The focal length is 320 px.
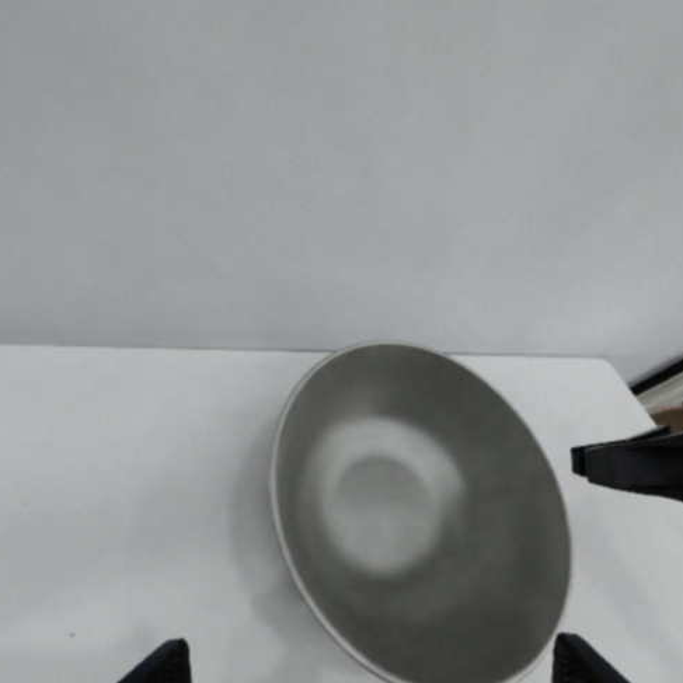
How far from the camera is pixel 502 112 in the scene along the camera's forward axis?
0.704 ft

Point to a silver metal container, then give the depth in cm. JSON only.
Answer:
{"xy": [393, 441], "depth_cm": 29.2}

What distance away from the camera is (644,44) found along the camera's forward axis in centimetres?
20.0

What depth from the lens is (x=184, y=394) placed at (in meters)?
0.271

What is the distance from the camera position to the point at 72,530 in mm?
195

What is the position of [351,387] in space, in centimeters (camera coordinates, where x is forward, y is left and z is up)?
(26.7, -1.4, -4.6)

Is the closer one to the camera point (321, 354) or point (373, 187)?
point (373, 187)

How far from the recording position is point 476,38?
186 mm

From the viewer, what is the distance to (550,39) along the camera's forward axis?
0.627ft

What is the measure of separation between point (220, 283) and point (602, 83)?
0.288 m

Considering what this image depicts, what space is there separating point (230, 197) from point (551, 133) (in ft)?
0.719

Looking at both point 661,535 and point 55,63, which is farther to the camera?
point 661,535

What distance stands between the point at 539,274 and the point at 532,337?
0.157m

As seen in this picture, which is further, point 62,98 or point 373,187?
point 373,187

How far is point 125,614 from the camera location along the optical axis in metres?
0.173

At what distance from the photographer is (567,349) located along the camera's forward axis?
54.2cm

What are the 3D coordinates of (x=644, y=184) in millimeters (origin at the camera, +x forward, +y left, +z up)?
(282, -284, 138)

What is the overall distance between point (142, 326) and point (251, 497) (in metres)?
0.156
